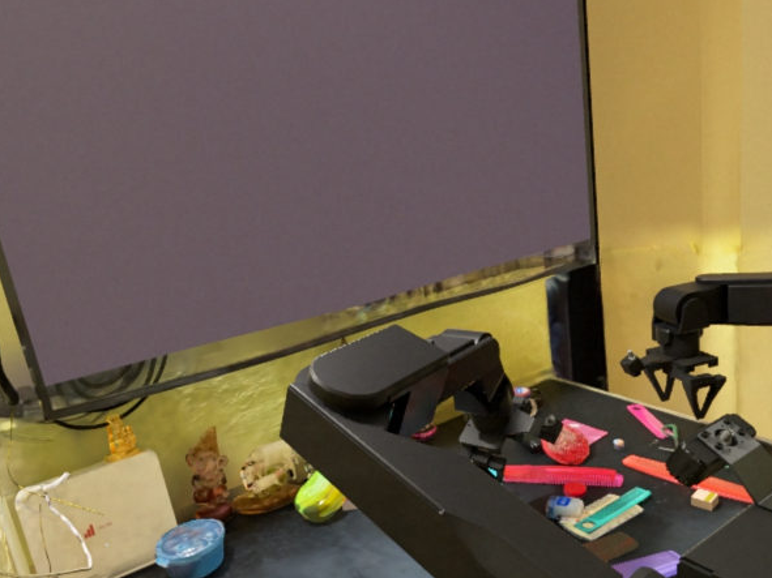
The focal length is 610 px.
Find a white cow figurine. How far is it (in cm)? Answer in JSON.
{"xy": [267, 482], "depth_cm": 104.4}
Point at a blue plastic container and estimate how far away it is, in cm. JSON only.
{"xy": [210, 536], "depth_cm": 90.9}
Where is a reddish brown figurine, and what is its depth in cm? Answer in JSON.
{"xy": [214, 509], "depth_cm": 103.8}
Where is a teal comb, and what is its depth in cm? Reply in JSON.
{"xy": [598, 517], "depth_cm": 88.8}
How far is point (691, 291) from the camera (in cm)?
95.6
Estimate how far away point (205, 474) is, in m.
1.02
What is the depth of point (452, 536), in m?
0.47
